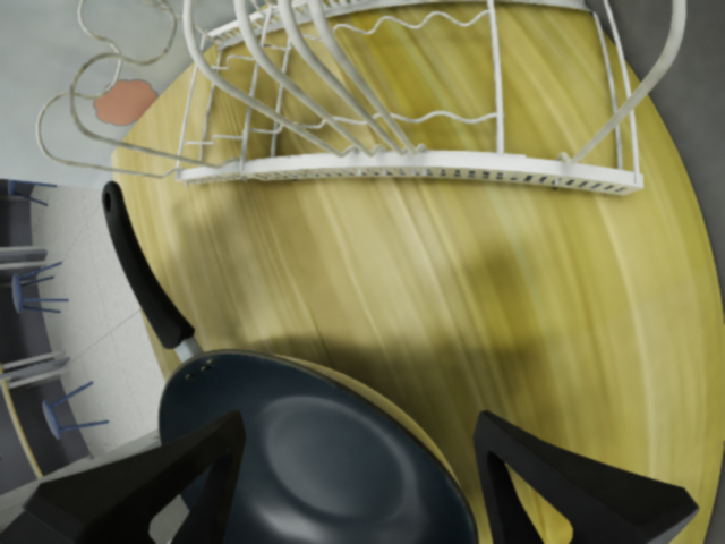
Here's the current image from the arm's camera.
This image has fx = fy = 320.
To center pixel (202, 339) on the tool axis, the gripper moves 18 centimetres to the left and 8 centimetres down.
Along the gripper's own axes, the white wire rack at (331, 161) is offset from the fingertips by 2 centimetres to the left, 9 centimetres up and 15 centimetres forward.
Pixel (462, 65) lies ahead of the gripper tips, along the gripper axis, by 17 centimetres.
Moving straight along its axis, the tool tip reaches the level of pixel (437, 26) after 19 centimetres.
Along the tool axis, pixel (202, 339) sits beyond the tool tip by 21 centimetres.
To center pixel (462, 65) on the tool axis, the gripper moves 8 centimetres to the right and 18 centimetres up.
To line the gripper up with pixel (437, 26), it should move 7 centimetres to the right and 22 centimetres up.
